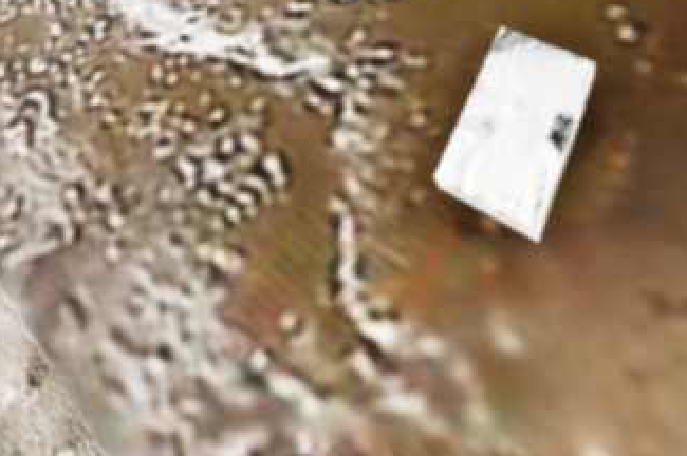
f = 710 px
Can you tell whether the small white block is broader than 2 in? Answer in JSON. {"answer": false}
distance camera the small white block
Answer in inches. Answer in JSON. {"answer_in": 5}
